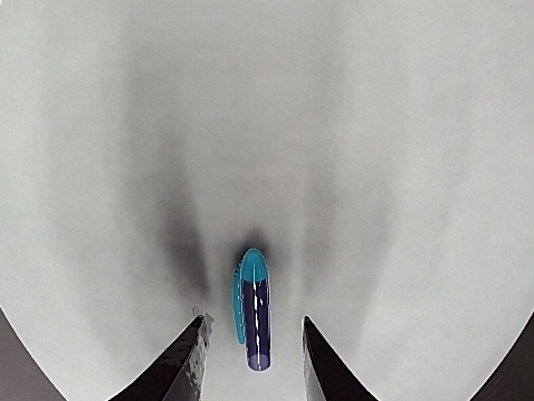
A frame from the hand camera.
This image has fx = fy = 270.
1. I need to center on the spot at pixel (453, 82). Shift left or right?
right
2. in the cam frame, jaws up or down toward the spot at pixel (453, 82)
up
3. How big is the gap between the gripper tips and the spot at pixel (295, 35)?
11.0 centimetres
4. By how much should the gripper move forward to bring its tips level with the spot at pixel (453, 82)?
1.3 centimetres
